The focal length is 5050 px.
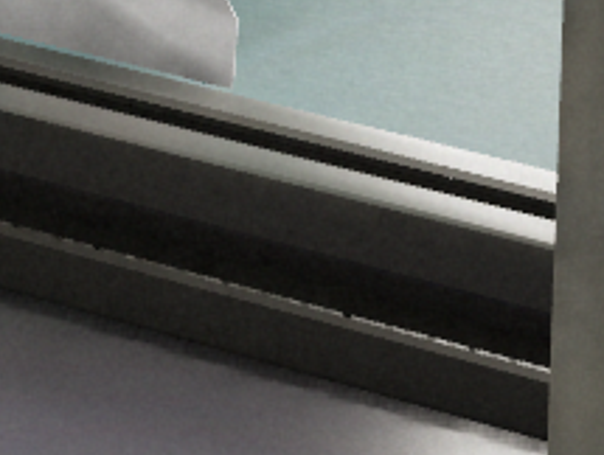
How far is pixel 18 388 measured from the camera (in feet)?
1.626

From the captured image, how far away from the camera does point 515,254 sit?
0.477m

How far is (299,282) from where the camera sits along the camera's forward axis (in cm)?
50.1

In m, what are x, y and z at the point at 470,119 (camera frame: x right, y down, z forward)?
(0.019, -0.012, 0.574)

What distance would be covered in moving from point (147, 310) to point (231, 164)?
0.020 meters

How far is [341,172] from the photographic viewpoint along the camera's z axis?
49.4 centimetres

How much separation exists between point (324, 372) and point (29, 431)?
0.030 m

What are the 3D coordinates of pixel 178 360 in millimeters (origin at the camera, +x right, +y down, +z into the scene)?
(-12, 13, 504)

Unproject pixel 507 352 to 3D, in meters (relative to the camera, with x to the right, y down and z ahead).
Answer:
(0.020, 0.012, 0.486)

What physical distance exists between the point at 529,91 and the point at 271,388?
0.097 meters

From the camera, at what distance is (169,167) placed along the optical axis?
500 mm

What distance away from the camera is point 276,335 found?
1.630 ft

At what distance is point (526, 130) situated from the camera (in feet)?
1.871

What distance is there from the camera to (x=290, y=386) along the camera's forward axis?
0.498 metres

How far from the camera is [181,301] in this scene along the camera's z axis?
50.3 centimetres
